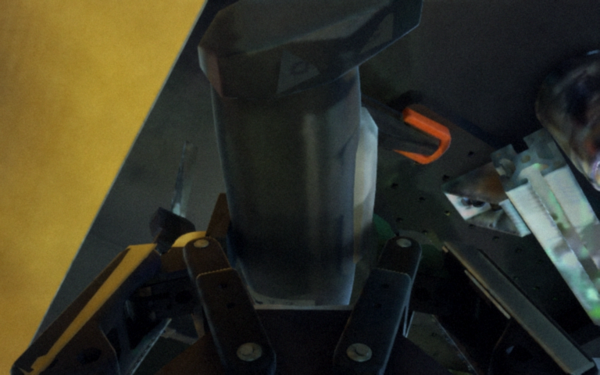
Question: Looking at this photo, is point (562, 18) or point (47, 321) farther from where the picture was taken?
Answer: point (47, 321)

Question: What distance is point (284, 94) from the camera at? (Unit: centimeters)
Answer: 14.1 centimeters

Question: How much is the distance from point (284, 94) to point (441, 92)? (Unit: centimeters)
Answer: 23.5 centimeters

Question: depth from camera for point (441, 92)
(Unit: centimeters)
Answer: 35.3 centimeters

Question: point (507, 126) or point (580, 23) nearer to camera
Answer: point (580, 23)

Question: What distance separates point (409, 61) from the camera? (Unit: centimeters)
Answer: 33.8 centimeters

